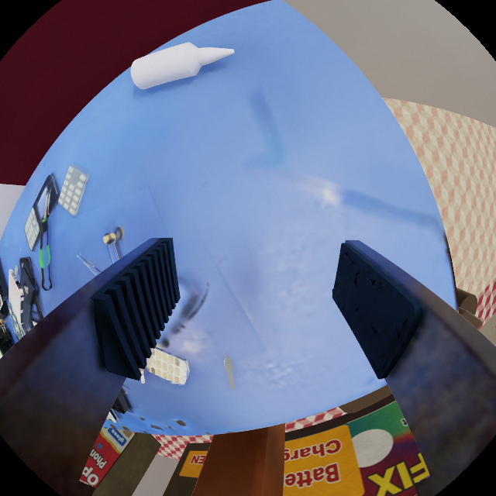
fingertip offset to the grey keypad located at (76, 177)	left: 0.193 m, up: 0.048 m and forward: 0.120 m
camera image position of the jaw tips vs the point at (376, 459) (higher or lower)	higher
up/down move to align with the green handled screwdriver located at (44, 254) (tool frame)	down: 0.035 m
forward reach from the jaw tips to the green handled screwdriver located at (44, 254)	0.099 m
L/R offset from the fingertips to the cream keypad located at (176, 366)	left: 0.072 m
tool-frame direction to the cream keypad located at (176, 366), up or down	down
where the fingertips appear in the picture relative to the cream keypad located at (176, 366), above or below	above
